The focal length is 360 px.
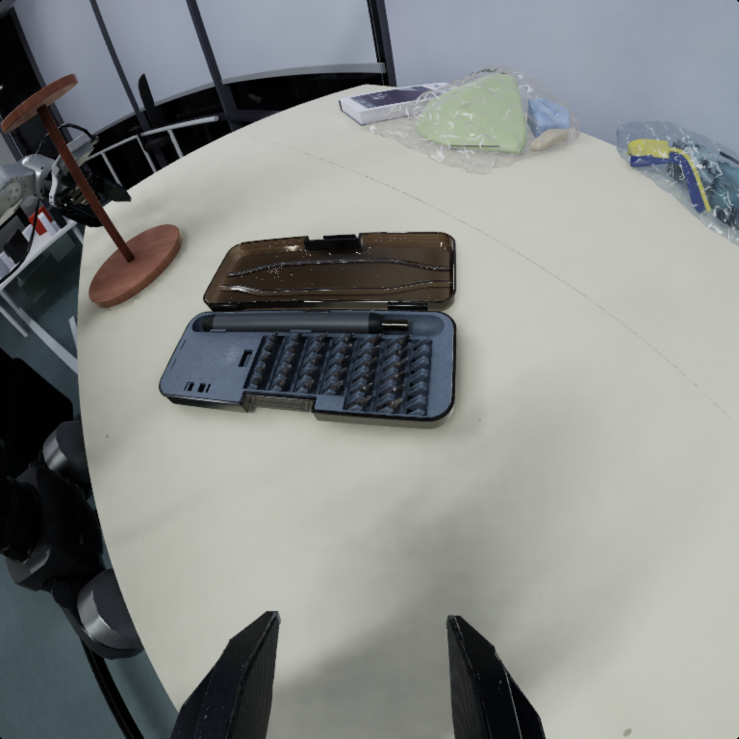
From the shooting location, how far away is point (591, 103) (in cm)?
44.6

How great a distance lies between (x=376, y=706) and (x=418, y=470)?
0.434 feet

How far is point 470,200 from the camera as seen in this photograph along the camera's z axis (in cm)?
33.5

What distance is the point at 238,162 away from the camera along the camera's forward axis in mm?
517

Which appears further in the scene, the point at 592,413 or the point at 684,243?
the point at 684,243

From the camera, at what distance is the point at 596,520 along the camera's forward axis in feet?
0.51

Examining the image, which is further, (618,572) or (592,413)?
(592,413)

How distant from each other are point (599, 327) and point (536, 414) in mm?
94

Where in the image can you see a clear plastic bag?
(452, 134)

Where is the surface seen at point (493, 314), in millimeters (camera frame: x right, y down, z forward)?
(89, -40, 245)

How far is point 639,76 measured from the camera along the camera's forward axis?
33.2cm

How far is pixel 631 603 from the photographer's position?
0.410 ft

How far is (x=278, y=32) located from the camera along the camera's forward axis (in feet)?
3.04

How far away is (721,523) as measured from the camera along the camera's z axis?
0.13 metres

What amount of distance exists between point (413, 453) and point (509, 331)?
11.0cm

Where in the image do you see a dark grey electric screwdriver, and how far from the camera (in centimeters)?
(349, 322), 22.8 centimeters

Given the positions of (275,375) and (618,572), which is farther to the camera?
(275,375)

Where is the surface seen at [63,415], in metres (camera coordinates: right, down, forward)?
(-1.265, 0.189, 1.103)

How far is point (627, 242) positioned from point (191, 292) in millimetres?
431

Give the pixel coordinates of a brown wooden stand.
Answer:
(152,254)
